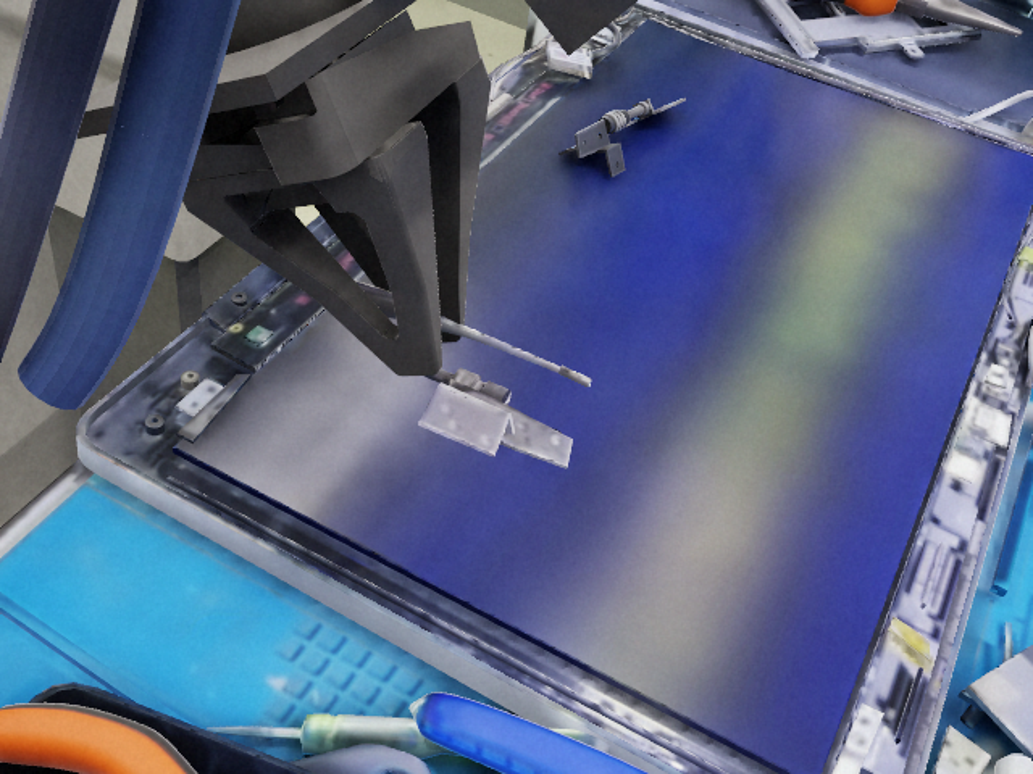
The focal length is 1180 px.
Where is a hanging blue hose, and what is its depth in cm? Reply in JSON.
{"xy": [123, 258], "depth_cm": 14.5}
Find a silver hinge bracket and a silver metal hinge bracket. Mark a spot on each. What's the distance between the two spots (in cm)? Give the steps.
Silver hinge bracket: at (480, 416), depth: about 30.2 cm
Silver metal hinge bracket: at (594, 139), depth: about 49.2 cm
Difference in the image plane: about 11.9 cm
Depth difference = 49.2 - 30.2 = 19.0 cm
Total distance = sqrt(difference in the image plane^2 + depth difference^2) = sqrt(11.9^2 + 19.0^2) = 22.4 cm
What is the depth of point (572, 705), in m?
0.32
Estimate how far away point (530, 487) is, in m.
0.37
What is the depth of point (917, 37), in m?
0.62
